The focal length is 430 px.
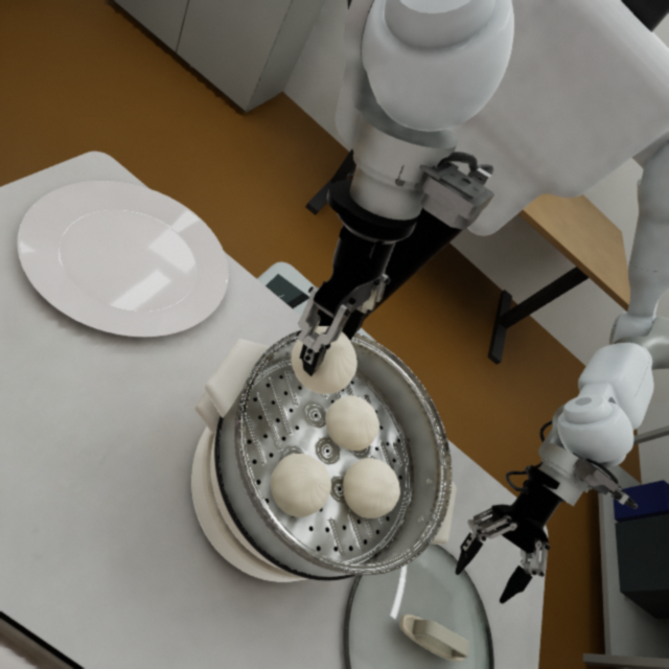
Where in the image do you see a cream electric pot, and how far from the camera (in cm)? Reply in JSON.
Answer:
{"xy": [211, 485], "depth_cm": 53.6}

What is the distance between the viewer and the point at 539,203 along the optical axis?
192.2 centimetres

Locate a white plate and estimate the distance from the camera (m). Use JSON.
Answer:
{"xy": [139, 245], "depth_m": 0.746}

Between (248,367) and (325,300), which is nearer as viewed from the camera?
(325,300)

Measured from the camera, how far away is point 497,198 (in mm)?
801

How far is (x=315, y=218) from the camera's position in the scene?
2.238 m

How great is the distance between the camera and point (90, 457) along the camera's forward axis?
1.840ft

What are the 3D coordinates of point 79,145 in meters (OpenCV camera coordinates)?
(-1.011, -0.749, 1.707)

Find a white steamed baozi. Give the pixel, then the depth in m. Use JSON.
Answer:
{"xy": [307, 487], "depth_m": 0.480}

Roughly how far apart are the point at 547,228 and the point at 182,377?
1693 millimetres

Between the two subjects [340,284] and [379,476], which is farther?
[379,476]

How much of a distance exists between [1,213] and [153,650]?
0.647 meters

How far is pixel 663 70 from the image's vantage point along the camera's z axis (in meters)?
0.594

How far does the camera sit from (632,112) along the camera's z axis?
627 millimetres

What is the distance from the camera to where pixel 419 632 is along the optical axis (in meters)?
0.620

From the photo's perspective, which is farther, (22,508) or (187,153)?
(187,153)

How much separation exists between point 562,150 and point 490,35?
0.539 m

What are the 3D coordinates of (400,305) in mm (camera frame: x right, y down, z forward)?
(347, -150, 2249)

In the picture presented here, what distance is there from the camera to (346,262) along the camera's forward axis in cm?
37.6

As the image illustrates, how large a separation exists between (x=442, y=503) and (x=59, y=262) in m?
0.653
